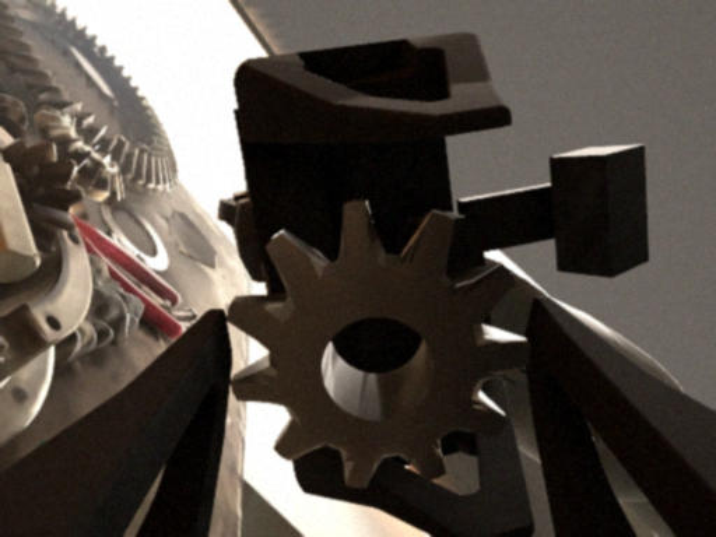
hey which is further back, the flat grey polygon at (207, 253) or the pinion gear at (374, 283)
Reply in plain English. Between the flat grey polygon at (207, 253) and the pinion gear at (374, 283), the greater distance from the camera belongs to the flat grey polygon.
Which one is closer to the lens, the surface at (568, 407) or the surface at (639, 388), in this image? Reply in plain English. In this photo, of the surface at (568, 407) and the surface at (639, 388), the one closer to the camera is the surface at (639, 388).
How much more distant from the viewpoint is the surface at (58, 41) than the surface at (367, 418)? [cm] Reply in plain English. Subtracting the depth of the surface at (367, 418) from that of the surface at (58, 41) gives 60.6 centimeters.
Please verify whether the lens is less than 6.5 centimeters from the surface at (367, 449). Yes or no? no
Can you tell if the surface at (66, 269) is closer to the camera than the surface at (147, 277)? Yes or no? yes
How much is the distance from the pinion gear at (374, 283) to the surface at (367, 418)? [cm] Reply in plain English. The actual distance between the pinion gear at (374, 283) and the surface at (367, 418) is close to 2.6 centimeters.
